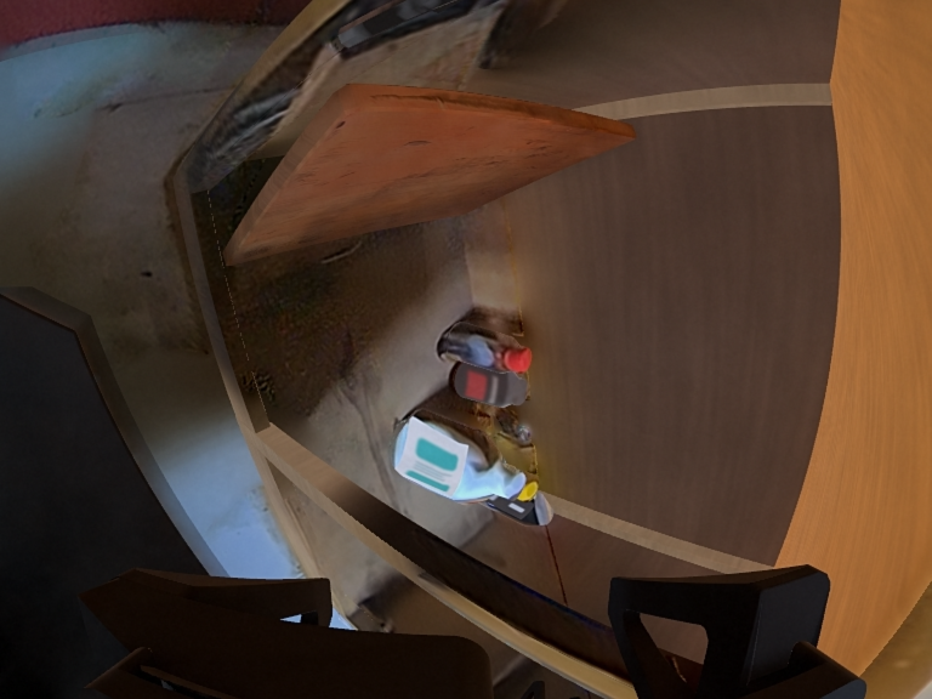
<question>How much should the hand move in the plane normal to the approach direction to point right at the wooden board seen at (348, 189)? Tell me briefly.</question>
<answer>Go 4.1 in left and 9.6 in up.</answer>
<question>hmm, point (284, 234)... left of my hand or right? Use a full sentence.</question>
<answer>To bring the tool in line with point (284, 234), nudge it left.</answer>
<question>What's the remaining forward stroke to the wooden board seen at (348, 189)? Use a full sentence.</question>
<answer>Along the gripper's pointing direction, the wooden board seen at (348, 189) lies ahead of the fingertips by 8.4 in.</answer>
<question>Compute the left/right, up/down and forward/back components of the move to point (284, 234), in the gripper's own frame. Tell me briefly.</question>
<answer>You'd move 7.7 in left, 9.1 in up and 11.1 in forward.</answer>
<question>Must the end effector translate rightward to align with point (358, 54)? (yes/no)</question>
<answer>no</answer>
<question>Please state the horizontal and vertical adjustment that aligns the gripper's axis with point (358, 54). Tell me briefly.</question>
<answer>Shift 1.9 in left and 8.5 in up.</answer>
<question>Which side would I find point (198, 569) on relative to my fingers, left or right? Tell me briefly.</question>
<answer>Relative to my fingers, point (198, 569) is on my left.</answer>
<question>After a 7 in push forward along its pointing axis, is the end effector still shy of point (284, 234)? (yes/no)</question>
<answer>yes</answer>
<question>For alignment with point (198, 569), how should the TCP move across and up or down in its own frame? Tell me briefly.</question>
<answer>Move the gripper 10.0 in left and 4.2 in down.</answer>
